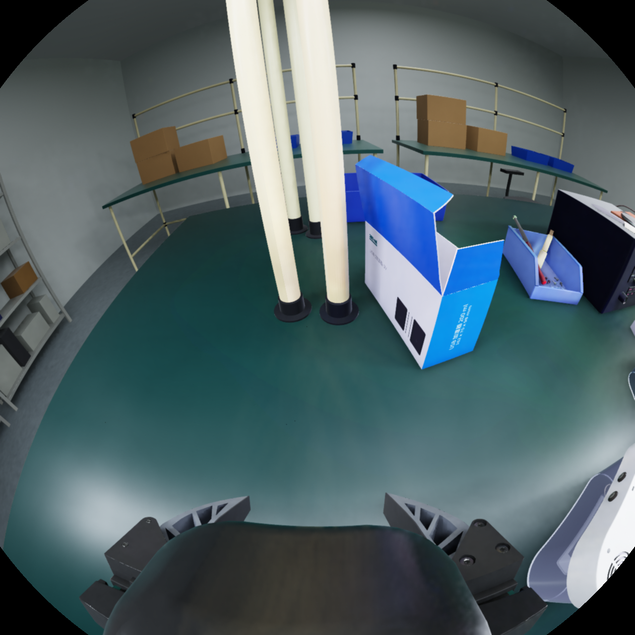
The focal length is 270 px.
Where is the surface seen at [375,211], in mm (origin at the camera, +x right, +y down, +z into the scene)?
(64, -116, 276)

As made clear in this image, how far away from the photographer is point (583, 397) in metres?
0.200

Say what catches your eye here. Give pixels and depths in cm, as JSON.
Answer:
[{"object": "open box", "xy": [431, 287], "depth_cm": 21.8}]

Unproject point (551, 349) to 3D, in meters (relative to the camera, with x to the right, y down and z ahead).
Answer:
(0.310, 0.042, 0.261)

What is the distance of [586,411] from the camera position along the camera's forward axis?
0.187 m

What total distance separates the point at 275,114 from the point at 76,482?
63.6 cm

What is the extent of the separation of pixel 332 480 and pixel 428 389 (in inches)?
5.16

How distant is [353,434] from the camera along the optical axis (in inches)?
8.98

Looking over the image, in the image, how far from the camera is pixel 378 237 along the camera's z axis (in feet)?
1.000

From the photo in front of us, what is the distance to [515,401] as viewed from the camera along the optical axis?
0.731 feet

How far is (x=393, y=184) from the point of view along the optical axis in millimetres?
202

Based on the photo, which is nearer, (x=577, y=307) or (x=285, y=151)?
(x=577, y=307)

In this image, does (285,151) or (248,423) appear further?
(285,151)

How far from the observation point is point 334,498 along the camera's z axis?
0.185 meters

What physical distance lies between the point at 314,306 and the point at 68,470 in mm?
400

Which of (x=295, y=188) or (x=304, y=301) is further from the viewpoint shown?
(x=295, y=188)

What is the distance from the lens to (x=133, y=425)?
0.242m

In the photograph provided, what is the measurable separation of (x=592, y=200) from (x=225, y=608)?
71.1 cm
